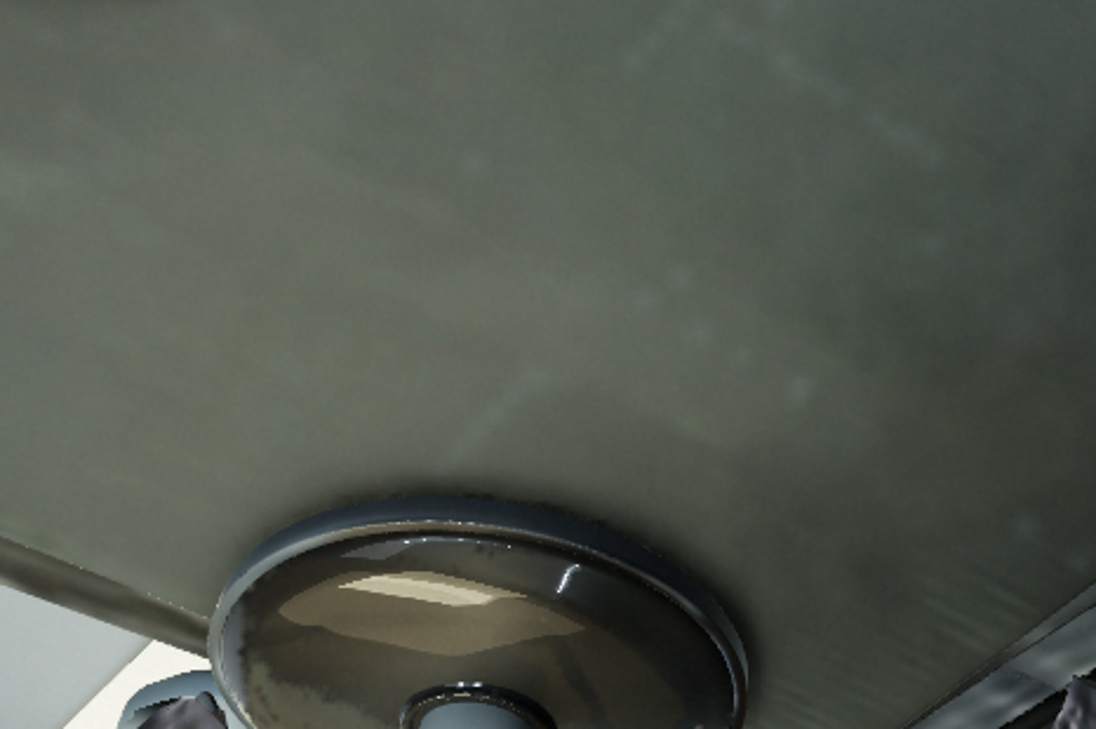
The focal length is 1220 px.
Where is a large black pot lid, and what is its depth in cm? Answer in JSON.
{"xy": [405, 716], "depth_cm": 26.4}
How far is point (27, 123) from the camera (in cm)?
18.9
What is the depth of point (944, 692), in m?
0.281
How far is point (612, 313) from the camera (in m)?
0.209
